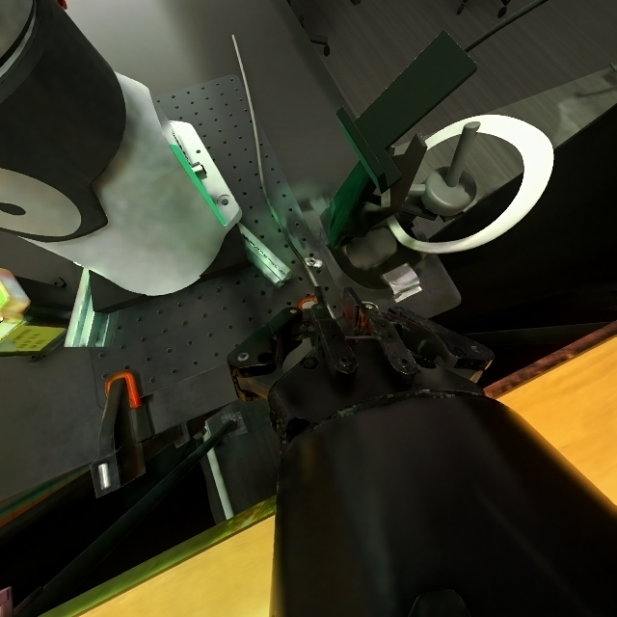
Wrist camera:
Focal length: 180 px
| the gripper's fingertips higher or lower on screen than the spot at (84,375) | higher |
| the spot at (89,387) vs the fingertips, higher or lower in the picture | lower |
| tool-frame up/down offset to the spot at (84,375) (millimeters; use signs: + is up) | -105 |
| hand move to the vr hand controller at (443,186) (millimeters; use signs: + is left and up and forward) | [-101, 90, 32] |
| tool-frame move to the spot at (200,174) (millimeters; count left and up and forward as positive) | [126, 101, 71] |
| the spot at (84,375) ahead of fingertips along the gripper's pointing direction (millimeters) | 9 |
